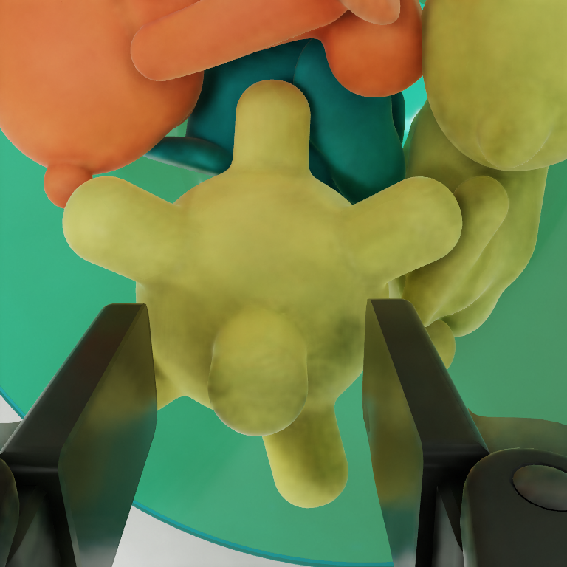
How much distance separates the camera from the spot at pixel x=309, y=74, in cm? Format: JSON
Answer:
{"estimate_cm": 11.1}
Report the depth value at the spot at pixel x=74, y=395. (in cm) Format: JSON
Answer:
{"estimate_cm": 6.2}
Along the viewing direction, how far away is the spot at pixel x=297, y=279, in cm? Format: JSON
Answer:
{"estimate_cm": 9.1}
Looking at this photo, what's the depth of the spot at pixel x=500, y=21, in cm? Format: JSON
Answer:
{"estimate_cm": 7.8}
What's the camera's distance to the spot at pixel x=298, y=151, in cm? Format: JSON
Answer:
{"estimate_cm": 10.6}
